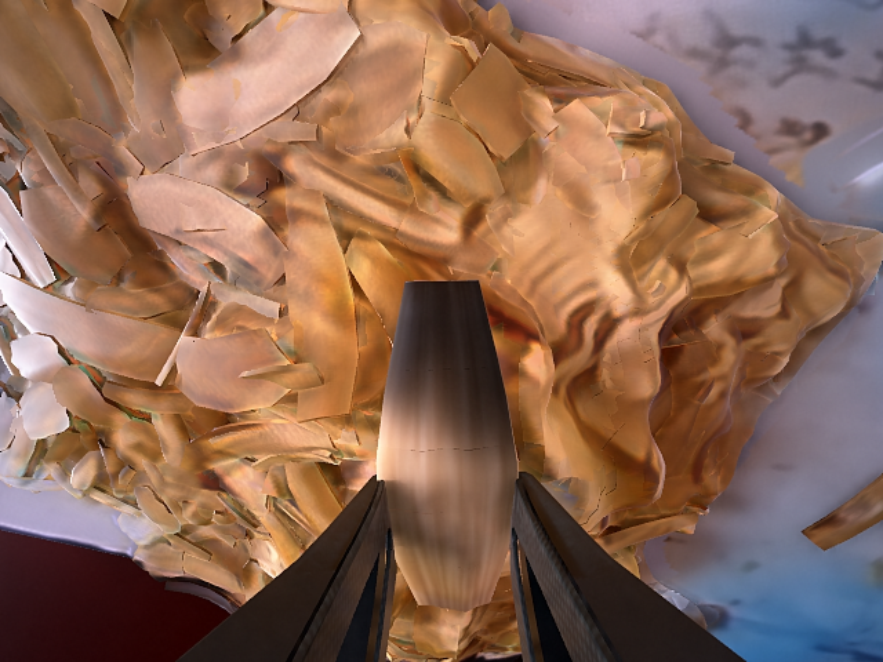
Taken left-right from the claw, the brown offcut at (846, 517) is located 17.8 centimeters to the right.
Depth-wise, along the approach, the brown offcut at (846, 517) lies in front of the fingers by 5.3 centimeters.
